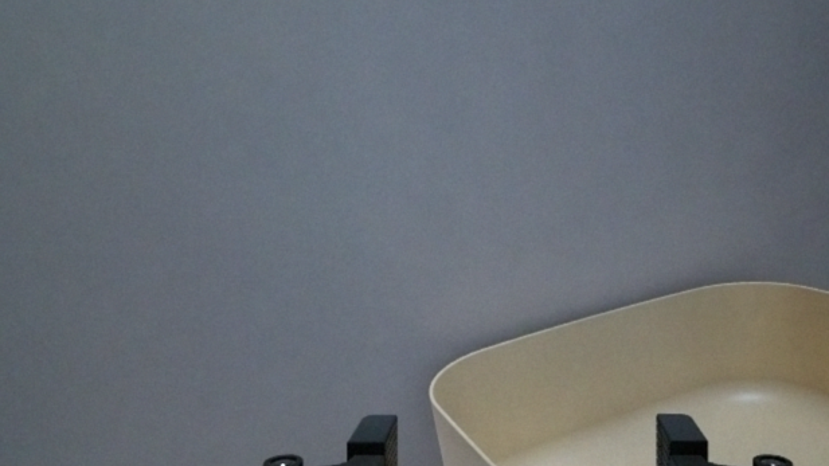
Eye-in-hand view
Input: Which side of the fingers is the point at (38, 32) on, and how far over, in m?
Output: To line the gripper up with the point at (38, 32), it needs to move 0.20 m left.
Input: Give the straight-line distance between the point at (617, 164) and the tool tip. Report lengths in m.
Output: The distance separating the point at (617, 164) from the fingertips is 0.30 m.
Input: How far should you strafe to line up with the point at (156, 253), in m?
Output: The arm's lateral step to align the jaws with the point at (156, 253) is 0.17 m left.
Input: Forward distance along the tool axis, fingertips to the point at (38, 32), in m?
Output: The approach depth from the fingertips to the point at (38, 32) is about 0.15 m.
Input: How far is the point at (38, 32) displaced vertically from the end effector's aim, in the end effector frame, in m?
Output: In the gripper frame, the vertical correction needed to align with the point at (38, 32) is 0.12 m up.
Input: Going 0.083 m along the direction the fingers point: short of the point at (156, 253) still? Reply YES or NO.
Output: YES.
